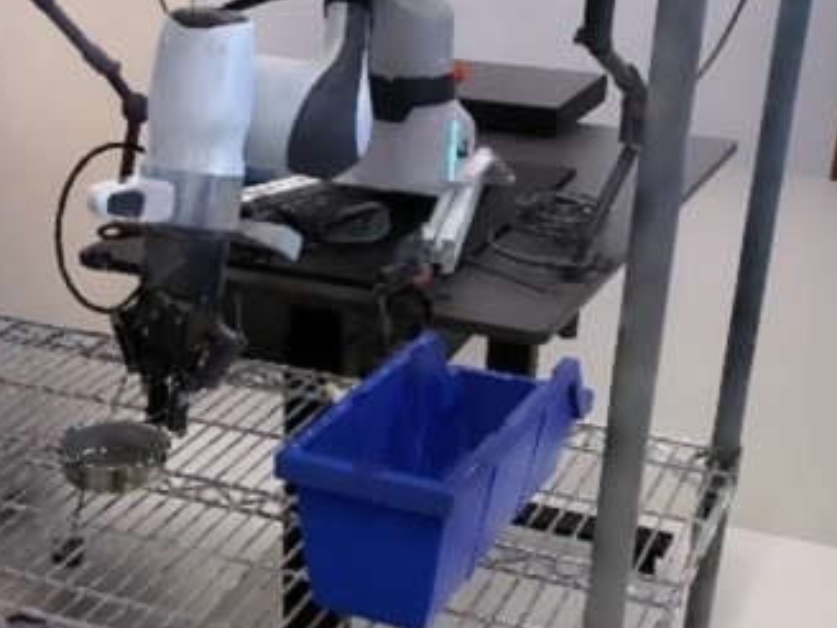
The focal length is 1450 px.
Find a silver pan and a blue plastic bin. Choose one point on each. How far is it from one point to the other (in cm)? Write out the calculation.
Silver pan: at (131, 460), depth: about 128.1 cm
Blue plastic bin: at (442, 491), depth: about 98.7 cm
Gap across the image: about 24.3 cm
Depth gap = 128.1 - 98.7 = 29.4 cm
Distance = sqrt(gap across the image^2 + depth gap^2) = sqrt(24.3^2 + 29.4^2) = 38.1 cm
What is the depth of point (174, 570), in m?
2.582
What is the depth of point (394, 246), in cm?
174.0
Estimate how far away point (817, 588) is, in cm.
252.6
